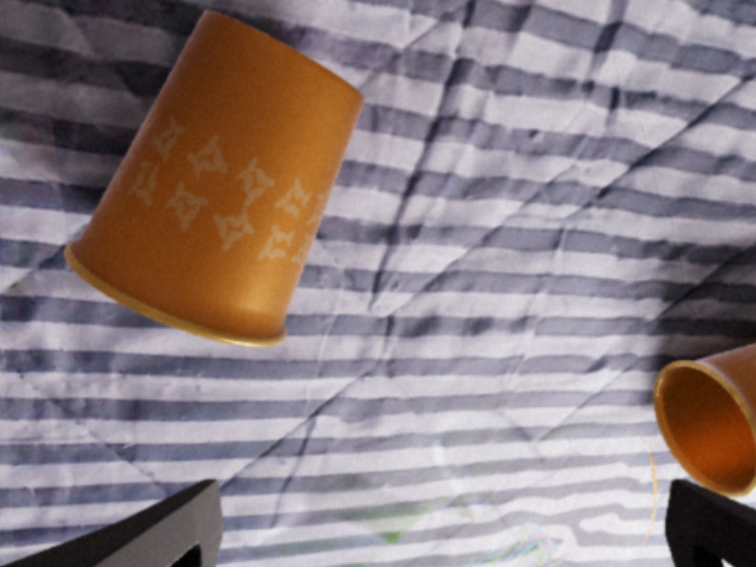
Input: The orange-brown paper cup seen at (251, 179) closer than 4 centimeters to the fingertips? (Y/N)
Output: N
Input: gripper has to go left to reach point (460, 141)? (Y/N)
Output: N
Input: From where this photo was taken, how far away is point (460, 141)?
Output: around 26.0 centimeters
Input: vertical distance from gripper axis to point (460, 141) (tool frame)?
Output: up 6.3 centimeters
Input: Forward gap along the tool axis between gripper tips and point (630, 348)?
Output: around 19.1 centimeters
Input: Measure the sideways offset of point (630, 348) from the jaws.
Output: right 10.4 centimeters
